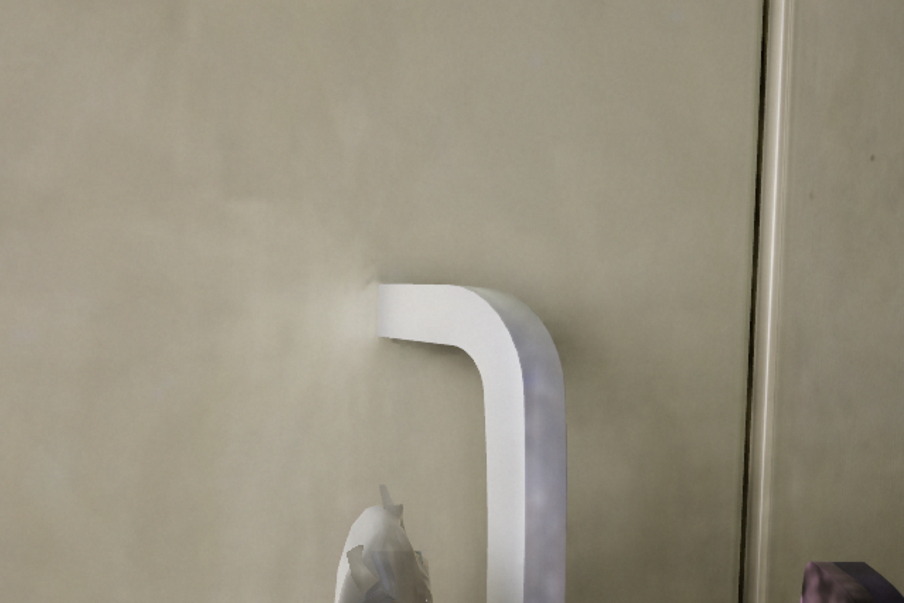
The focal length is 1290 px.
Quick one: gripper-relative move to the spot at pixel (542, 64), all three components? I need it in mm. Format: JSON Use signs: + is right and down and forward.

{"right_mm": -1, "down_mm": -68, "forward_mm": 58}

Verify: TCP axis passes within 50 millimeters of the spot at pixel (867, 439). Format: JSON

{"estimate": false}

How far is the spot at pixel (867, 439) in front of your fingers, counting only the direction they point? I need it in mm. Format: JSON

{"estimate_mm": 106}

